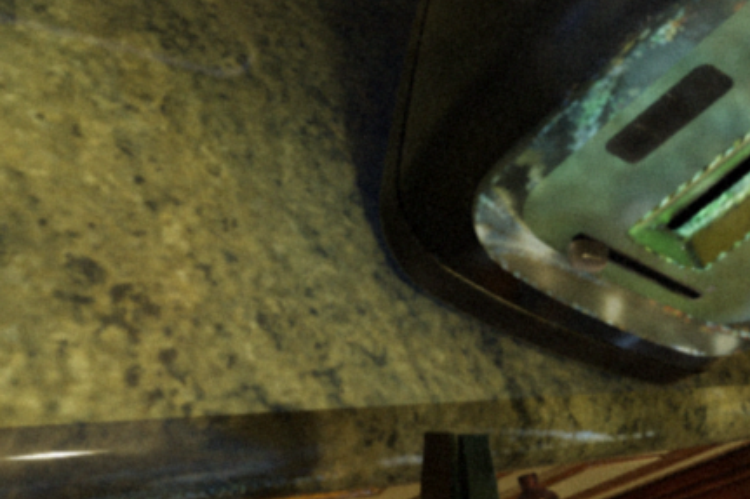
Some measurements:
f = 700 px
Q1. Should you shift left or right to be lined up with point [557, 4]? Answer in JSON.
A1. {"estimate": "right"}

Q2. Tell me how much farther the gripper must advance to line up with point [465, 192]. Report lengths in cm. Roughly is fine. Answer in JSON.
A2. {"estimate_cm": 8}

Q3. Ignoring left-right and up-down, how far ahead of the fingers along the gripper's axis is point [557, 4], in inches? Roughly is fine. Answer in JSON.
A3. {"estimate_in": 2}

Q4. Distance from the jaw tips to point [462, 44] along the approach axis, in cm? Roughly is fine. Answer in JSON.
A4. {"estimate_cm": 11}

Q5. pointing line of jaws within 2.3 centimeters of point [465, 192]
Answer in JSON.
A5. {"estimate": false}

